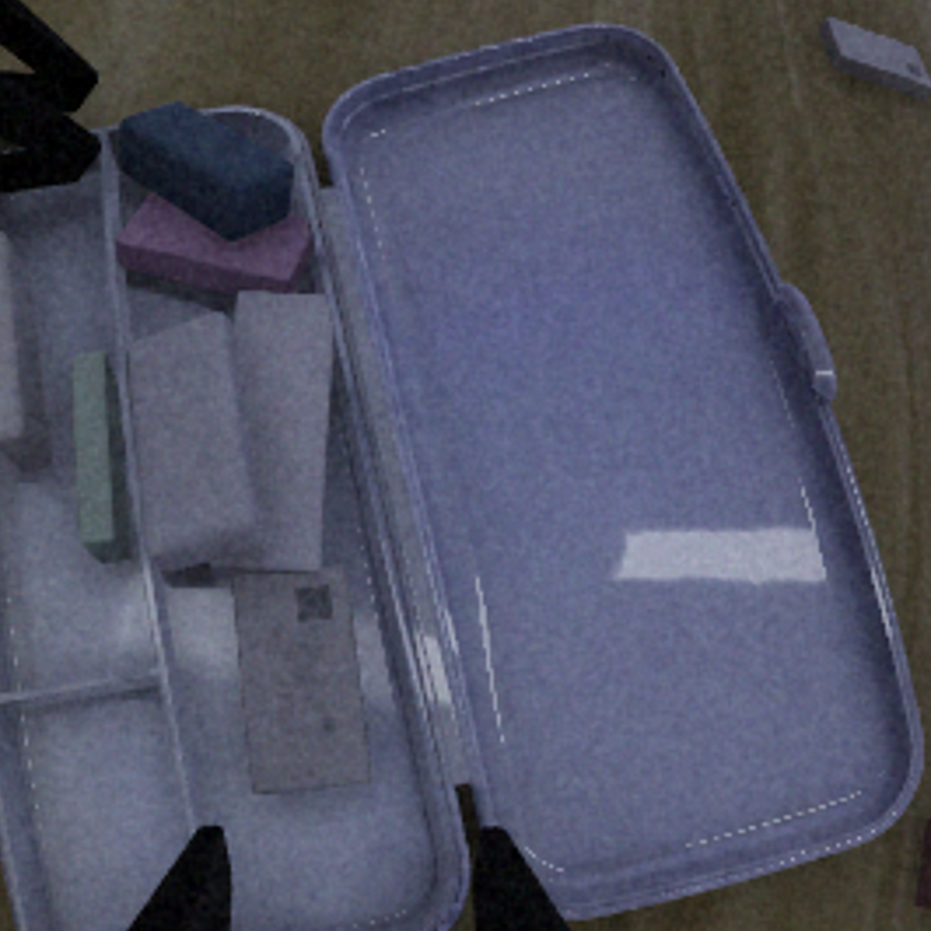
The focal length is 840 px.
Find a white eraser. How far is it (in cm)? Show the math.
Location: (306, 684)
Endpoints: (289, 574), (312, 790)
Size in pixels = √((312 − 289)² + (790 − 574)²) = 217 px
Real size ≈ 4.3 cm
Distance = focal length × real size ÷ size in pixels = 840 × 4.3 ÷ 217 = 16.6 cm
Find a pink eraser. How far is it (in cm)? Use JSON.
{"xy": [215, 264], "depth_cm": 17.7}
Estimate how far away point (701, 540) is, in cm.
16.4
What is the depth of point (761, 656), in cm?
15.6
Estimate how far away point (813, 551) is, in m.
0.157
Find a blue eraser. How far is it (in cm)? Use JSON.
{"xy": [155, 145], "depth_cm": 17.4}
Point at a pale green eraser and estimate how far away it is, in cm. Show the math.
Location: (103, 467)
Endpoints: (91, 353), (106, 563)
Size in pixels = √((106 − 91)² + (563 − 353)²) = 211 px
Real size ≈ 4.4 cm
Distance = focal length × real size ÷ size in pixels = 840 × 4.4 ÷ 211 = 17.5 cm
